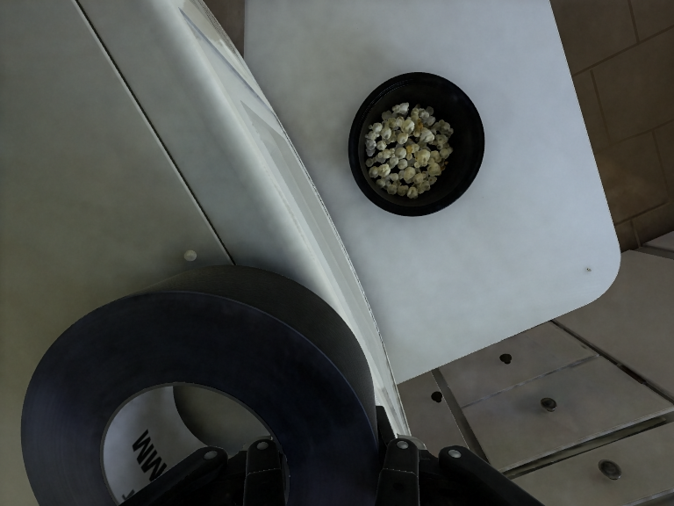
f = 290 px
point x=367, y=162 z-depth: 0.424 meters.
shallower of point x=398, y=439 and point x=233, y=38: Point x=398, y=439.
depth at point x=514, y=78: 0.412 meters.
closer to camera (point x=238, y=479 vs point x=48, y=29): Point x=238, y=479.
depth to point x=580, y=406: 0.723 meters.
